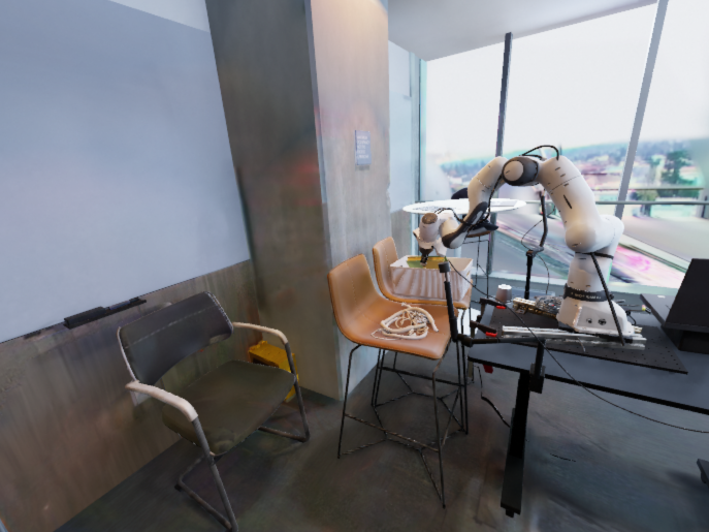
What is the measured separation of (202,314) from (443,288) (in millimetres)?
1208

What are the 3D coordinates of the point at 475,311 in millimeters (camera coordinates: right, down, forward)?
(1145, 441, 3034)

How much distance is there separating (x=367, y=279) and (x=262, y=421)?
796 mm

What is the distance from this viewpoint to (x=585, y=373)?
1.003 meters

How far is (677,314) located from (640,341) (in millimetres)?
130

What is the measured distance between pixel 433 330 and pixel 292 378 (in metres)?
0.710

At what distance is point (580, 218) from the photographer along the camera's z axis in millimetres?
1056

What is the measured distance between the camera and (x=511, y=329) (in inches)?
47.16

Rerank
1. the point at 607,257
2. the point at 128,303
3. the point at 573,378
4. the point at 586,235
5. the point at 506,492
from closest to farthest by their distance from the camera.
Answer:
the point at 573,378, the point at 586,235, the point at 607,257, the point at 506,492, the point at 128,303

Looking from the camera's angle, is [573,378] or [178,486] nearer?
[573,378]

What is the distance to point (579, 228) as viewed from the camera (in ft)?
3.394

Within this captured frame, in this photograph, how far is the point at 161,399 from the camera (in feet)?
3.601

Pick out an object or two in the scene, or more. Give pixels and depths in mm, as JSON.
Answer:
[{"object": "grey armchair", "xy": [208, 416], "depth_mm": 1262}, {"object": "brown leather chair", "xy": [353, 279], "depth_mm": 1481}]

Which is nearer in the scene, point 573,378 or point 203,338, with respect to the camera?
point 573,378

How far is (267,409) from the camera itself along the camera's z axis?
1.318 m

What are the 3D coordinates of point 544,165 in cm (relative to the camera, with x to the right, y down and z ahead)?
(66.8, -35.1, 114.9)

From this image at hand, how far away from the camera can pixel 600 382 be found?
95.9cm

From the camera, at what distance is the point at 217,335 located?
5.161 feet
